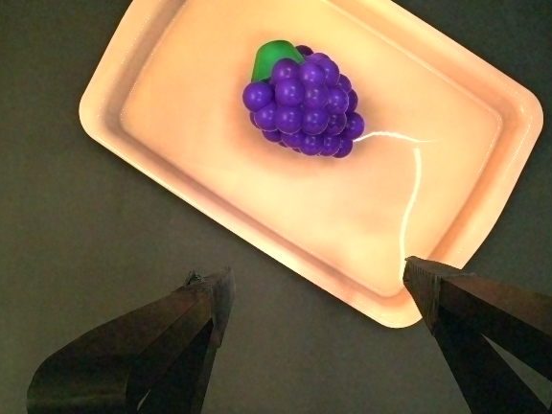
How far away from the viewer does point x=426, y=183 sit in meters?
Answer: 0.200 m.
What is the distance between the camera and point x=465, y=334 in meters?
Answer: The camera is 0.112 m from point x=465, y=334.
Identify the one closer to the camera: point x=57, y=202 or point x=500, y=299.
Answer: That's point x=500, y=299.
how far away is point x=426, y=183 from point x=57, y=202
Use meters.
Answer: Best guess: 0.209 m.
Range to point x=462, y=153 in meters?
Answer: Close to 0.199 m.
